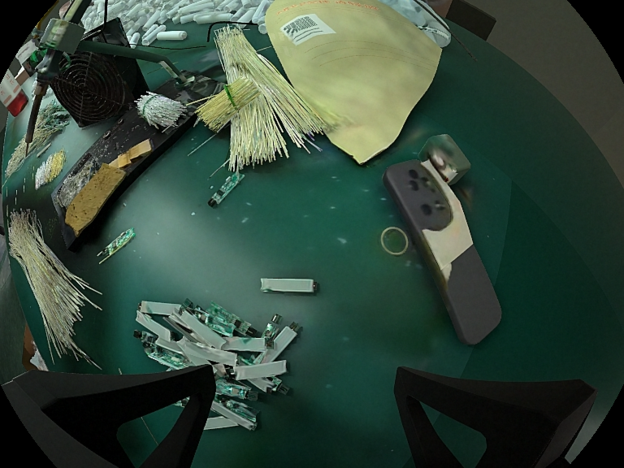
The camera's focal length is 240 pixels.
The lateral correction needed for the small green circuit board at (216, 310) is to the left.
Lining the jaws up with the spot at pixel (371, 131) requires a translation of 2 inches right and 6 inches up.
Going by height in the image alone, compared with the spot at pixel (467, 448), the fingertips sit higher.
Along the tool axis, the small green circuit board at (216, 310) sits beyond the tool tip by 2 inches.
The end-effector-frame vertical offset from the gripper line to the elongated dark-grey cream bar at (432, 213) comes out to 3 inches up.
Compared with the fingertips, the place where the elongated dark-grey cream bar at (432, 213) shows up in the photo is higher.
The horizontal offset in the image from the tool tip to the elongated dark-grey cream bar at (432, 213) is 4 inches right.
